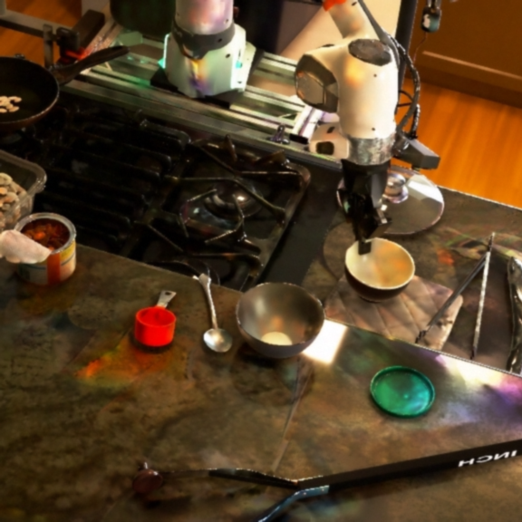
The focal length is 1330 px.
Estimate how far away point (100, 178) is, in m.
2.331
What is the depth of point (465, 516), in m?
1.684
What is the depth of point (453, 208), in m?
2.389
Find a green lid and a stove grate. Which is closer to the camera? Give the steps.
Green lid: pixel (396, 386), depth: about 182.9 cm
Stove grate: pixel (170, 164), depth: about 232.2 cm
Depths: 182.9 < 232.2
Closer: green lid
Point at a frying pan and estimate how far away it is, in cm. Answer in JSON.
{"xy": [33, 79], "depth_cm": 240.1}
